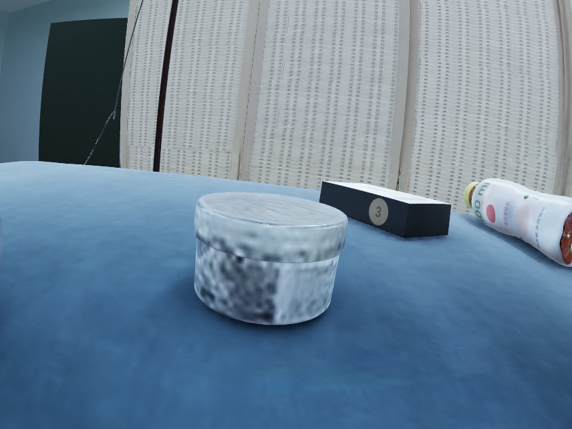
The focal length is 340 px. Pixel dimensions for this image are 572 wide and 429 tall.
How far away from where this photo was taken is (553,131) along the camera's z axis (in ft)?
2.371

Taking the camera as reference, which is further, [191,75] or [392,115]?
[191,75]

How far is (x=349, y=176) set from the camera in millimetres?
996

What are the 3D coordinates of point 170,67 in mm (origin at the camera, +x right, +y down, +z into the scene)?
(-395, -519, 1061)

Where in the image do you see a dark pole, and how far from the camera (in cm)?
(166, 69), 80.1 cm

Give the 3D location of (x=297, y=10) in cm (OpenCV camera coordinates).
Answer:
(4.9, -63.5, 92.8)

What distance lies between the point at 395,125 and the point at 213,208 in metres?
0.916

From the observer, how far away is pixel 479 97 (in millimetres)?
816

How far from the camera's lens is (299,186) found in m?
1.041

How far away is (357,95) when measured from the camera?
37.06 inches

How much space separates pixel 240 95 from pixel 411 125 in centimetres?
53.2

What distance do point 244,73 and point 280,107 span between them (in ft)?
0.547

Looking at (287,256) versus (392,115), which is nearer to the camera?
(287,256)

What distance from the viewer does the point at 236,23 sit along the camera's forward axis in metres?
0.985

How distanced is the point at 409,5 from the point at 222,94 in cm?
65.9

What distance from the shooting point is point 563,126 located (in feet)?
2.299

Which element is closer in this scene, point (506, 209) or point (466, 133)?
point (506, 209)

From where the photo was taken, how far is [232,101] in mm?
1044
